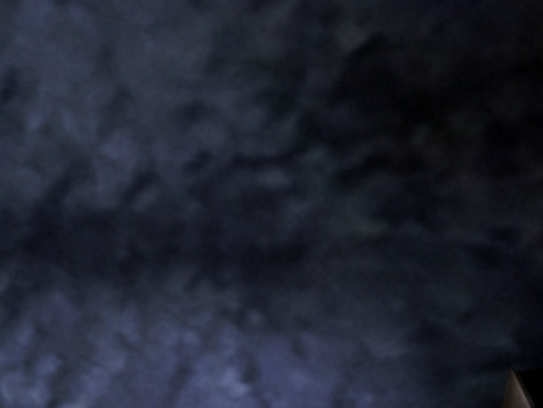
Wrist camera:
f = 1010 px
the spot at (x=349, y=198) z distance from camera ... 100 mm
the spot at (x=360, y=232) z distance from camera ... 102 mm
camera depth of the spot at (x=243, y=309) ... 105 mm
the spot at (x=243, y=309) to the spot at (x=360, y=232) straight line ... 15 mm
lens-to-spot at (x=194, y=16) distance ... 90 mm
